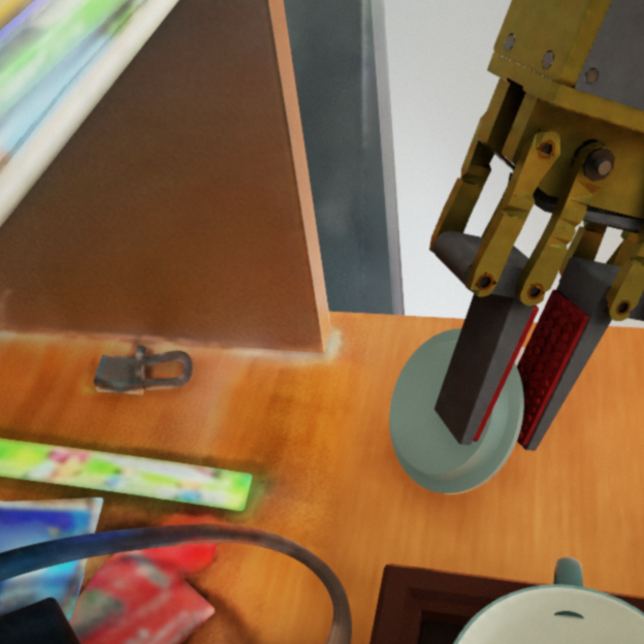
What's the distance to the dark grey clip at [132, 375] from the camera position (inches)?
16.6

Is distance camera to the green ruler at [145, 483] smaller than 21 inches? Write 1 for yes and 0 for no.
1

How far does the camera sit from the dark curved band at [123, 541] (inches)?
12.0

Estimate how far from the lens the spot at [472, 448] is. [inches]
12.5

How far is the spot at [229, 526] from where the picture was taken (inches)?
12.3

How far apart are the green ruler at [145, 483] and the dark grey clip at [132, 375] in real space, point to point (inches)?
2.5

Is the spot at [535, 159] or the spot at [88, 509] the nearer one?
spot at [535, 159]

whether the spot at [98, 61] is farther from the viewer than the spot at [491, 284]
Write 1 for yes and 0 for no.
0

